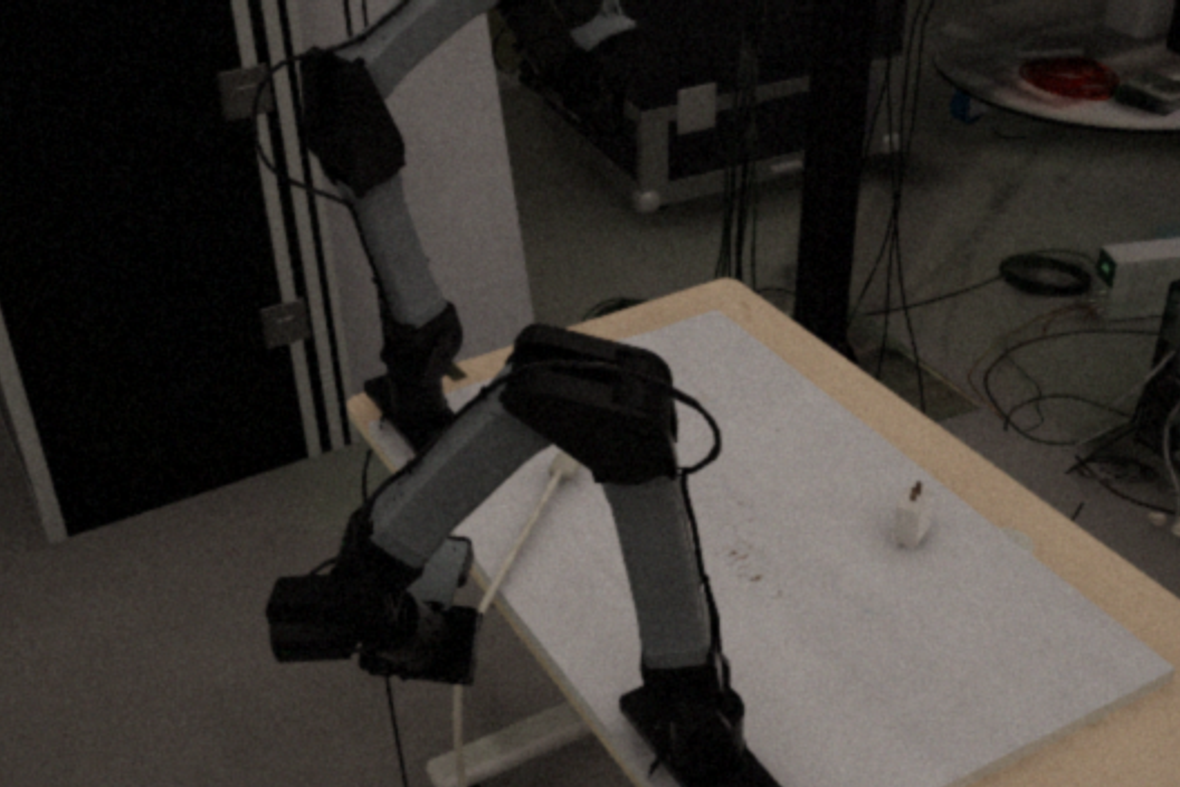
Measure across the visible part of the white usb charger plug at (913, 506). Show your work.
Physical size ≈ 6.9 cm
Edge pixels: (907, 545), (918, 481)
Size in the image = √((918 − 907)² + (545 − 481)²) = 65 px
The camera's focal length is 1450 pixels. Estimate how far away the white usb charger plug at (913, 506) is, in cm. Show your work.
Distance from the camera = focal length × physical size ÷ size in the image = 1450 × 6.9 ÷ 65 = 153.9 cm
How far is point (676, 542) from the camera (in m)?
1.111
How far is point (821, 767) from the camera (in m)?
1.296
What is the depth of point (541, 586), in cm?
151.0
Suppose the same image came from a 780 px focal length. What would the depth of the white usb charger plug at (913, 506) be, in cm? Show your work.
Distance from the camera = focal length × physical size ÷ size in the image = 780 × 6.9 ÷ 65 = 82.8 cm
